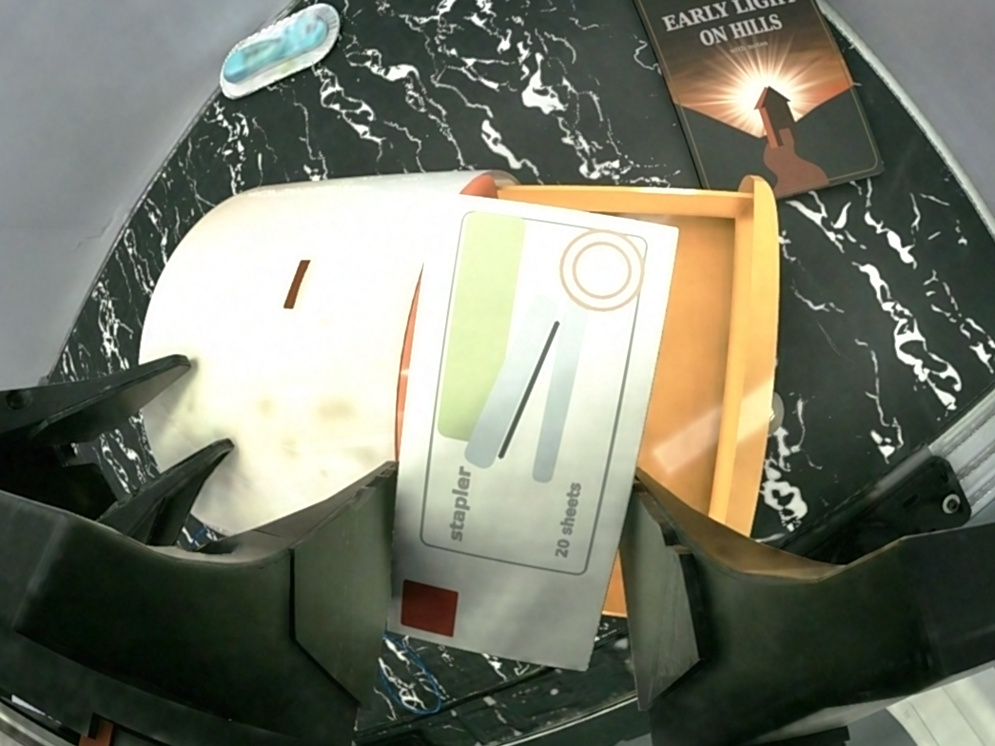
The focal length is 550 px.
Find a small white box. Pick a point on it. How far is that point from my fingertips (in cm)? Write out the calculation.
Where the fingertips would meet: pixel (512, 458), depth ≈ 14.0 cm
Small white box: pixel (519, 413), depth ≈ 11.8 cm
Ahead = object depth - fingertip depth = 11.8 - 14.0 = -2.2 cm
Right of the fingertips ≈ 0.3 cm
Down from the fingertips ≈ -1.5 cm
Straight-line distance = sqrt(ahead^2 + right^2 + down^2) = sqrt((-2.2)^2 + 0.3^2 + (-1.5)^2) = 2.7 cm
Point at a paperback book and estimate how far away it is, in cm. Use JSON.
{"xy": [750, 24], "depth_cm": 35.4}
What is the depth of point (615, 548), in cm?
11.9
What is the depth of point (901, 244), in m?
0.356
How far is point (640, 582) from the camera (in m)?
0.111
